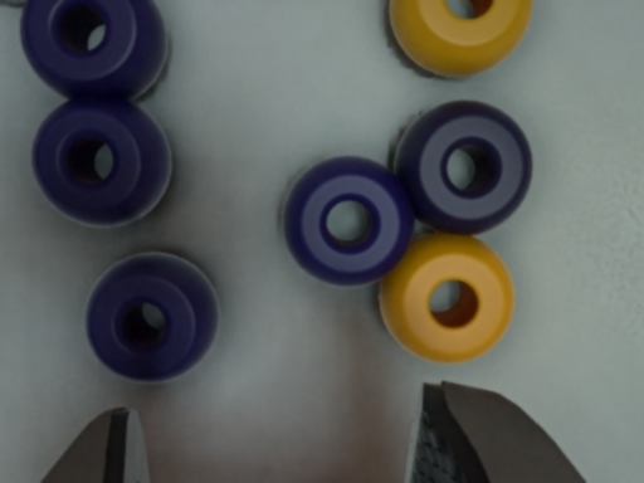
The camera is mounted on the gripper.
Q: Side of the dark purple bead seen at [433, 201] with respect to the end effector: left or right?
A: The answer is right.
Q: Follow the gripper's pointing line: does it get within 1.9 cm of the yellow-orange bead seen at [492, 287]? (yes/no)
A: No.
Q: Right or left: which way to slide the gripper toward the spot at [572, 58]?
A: Pretty sure it's right.
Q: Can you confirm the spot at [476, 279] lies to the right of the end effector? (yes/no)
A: Yes.
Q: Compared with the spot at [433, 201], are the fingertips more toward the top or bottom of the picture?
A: The fingertips are closer to the bottom edge than the spot at [433, 201].
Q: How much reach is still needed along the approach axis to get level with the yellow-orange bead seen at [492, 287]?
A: Approx. 3.9 cm.
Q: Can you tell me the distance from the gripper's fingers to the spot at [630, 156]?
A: Approximately 10.9 cm.
